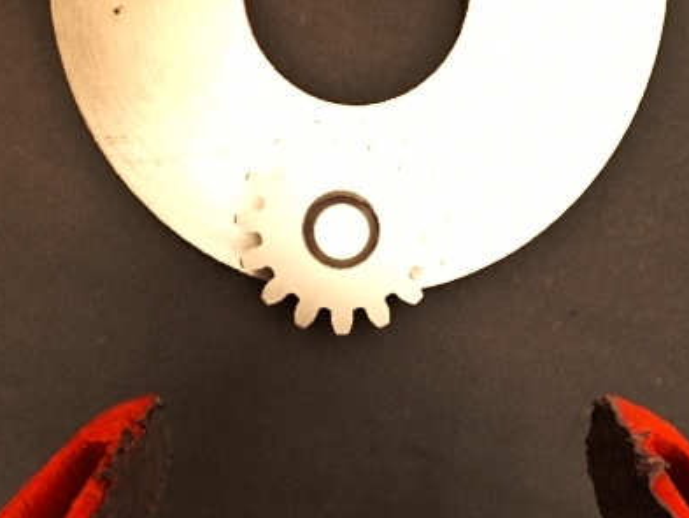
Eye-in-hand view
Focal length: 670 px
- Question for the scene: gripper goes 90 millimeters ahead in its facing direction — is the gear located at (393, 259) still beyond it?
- No
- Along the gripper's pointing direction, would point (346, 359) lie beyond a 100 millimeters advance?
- No
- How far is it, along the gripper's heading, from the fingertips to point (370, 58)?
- Something like 92 millimeters.
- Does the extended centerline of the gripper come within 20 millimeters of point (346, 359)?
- No
